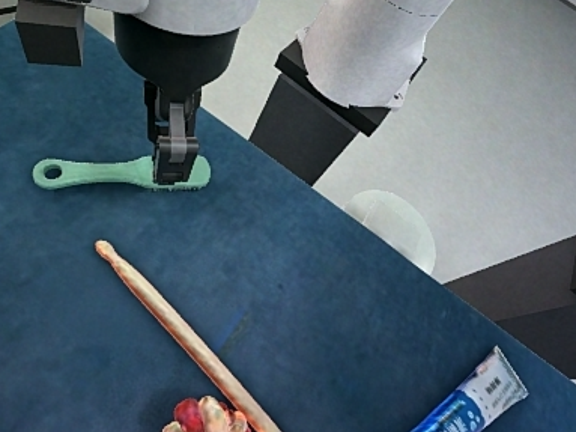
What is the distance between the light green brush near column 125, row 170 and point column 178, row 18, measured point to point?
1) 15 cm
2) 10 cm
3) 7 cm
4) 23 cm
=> 4) 23 cm
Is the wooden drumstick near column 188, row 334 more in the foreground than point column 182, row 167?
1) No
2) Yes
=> 1) No
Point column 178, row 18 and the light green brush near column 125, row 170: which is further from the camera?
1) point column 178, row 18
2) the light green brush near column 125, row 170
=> 2) the light green brush near column 125, row 170
